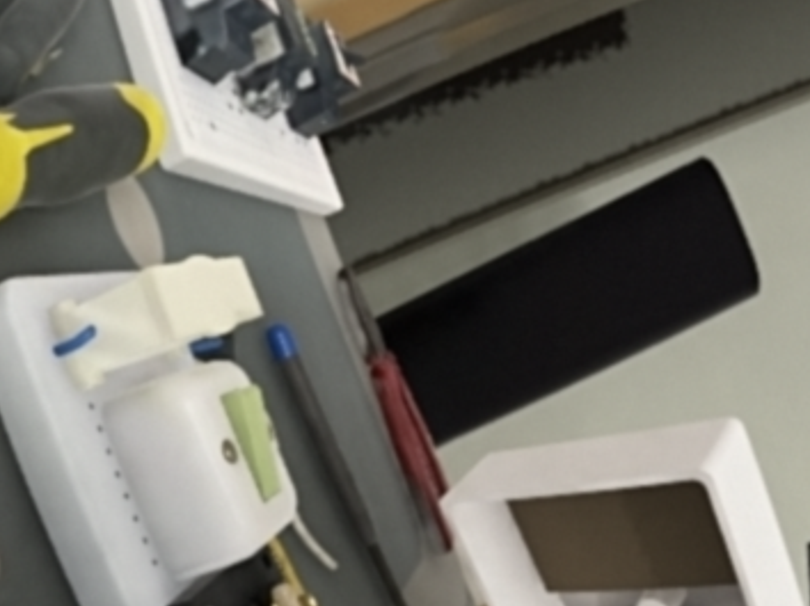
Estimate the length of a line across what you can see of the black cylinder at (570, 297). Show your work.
True size ≈ 19.6 cm
Opposite edges: (540, 236), (606, 370)
Size in the image = √((606 − 540)² + (370 − 236)²) = 149 px
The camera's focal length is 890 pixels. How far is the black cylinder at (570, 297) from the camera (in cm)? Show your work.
Depth = focal length × true size ÷ size in the image = 890 × 19.6 ÷ 149 = 117.1 cm
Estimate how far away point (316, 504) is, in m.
0.400
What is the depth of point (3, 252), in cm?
24.1
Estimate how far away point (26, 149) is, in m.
0.218
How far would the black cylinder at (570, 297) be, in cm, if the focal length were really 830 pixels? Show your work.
Depth = focal length × true size ÷ size in the image = 830 × 19.6 ÷ 149 = 109.2 cm
